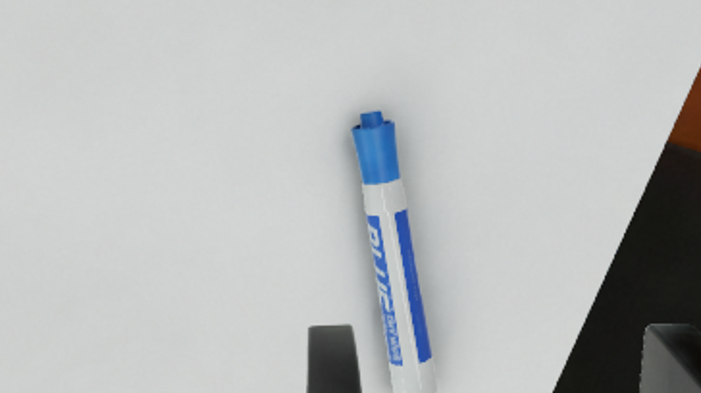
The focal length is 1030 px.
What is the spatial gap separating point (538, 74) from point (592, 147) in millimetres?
39

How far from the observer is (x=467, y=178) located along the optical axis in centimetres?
43.2

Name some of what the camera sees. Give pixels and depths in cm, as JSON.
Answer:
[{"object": "marker", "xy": [415, 357], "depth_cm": 42.4}]

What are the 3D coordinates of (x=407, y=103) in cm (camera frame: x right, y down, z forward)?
(2.3, -3.8, 42.4)

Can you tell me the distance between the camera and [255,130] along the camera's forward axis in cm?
41.9

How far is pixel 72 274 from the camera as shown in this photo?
421 millimetres

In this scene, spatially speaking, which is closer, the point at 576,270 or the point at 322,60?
the point at 322,60

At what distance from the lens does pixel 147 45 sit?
409 mm

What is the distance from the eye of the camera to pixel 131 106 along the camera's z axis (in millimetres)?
412

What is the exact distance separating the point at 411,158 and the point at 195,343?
0.393 ft

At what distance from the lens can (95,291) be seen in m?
0.42

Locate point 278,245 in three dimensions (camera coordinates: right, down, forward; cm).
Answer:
(-3.0, 2.1, 42.9)

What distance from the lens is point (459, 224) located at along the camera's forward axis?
435 millimetres

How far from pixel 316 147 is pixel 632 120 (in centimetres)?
13.1

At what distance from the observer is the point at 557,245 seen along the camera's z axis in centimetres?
44.2

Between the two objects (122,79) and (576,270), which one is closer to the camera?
(122,79)

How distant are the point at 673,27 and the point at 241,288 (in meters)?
0.21
